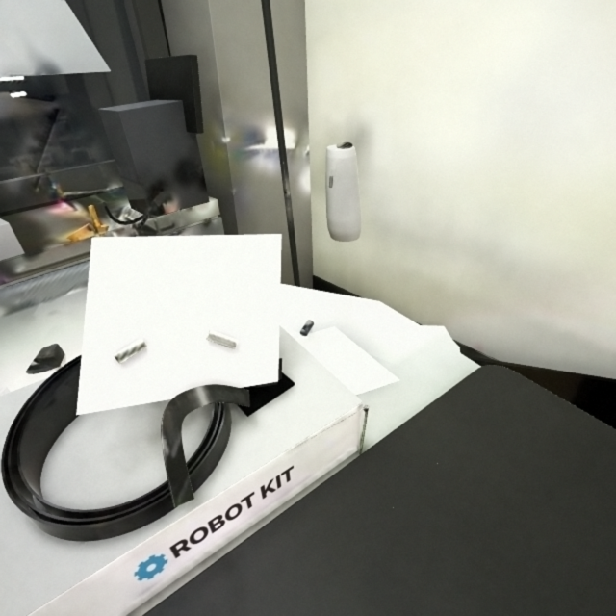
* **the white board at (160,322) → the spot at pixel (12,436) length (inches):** 8.0
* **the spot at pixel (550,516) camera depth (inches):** 17.2
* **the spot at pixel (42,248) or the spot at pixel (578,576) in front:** spot at pixel (578,576)
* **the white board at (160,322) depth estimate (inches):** 16.6
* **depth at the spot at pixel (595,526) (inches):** 16.8
